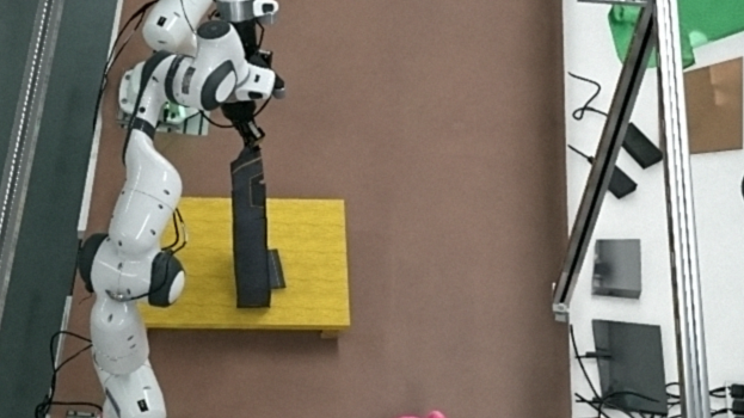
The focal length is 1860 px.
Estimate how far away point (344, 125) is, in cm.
481.0
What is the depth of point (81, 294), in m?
4.46
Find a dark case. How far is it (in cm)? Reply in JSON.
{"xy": [634, 355], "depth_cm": 443.0}
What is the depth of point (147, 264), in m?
3.64
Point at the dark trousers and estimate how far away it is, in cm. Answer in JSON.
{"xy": [252, 229], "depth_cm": 410.8}
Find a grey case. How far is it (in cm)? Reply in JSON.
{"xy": [623, 282], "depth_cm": 452.7}
